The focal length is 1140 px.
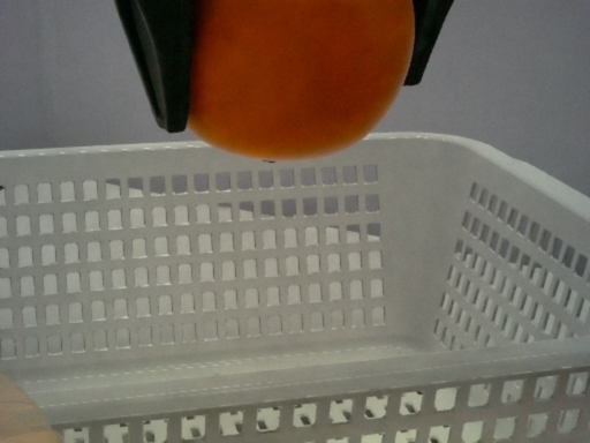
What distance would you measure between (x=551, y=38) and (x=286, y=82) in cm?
47.0

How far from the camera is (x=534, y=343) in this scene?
0.321 metres

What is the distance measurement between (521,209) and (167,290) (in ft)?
0.558

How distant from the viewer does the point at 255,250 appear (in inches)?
21.61

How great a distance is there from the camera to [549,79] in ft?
2.434

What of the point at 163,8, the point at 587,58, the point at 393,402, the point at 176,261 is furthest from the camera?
the point at 587,58

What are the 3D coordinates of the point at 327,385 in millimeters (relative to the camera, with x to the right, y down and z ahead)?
(9, 43, 299)

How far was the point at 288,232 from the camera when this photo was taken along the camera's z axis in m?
0.761

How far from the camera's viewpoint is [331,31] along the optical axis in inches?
11.85

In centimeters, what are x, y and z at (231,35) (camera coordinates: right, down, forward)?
(-1.7, -4.9, 30.0)

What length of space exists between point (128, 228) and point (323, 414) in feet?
0.784

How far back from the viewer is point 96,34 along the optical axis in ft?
3.092

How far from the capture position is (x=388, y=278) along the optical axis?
0.564 metres

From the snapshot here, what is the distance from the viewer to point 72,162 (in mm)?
528

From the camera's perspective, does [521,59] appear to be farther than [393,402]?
Yes

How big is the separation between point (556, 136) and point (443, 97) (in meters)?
0.084

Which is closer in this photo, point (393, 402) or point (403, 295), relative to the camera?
point (393, 402)
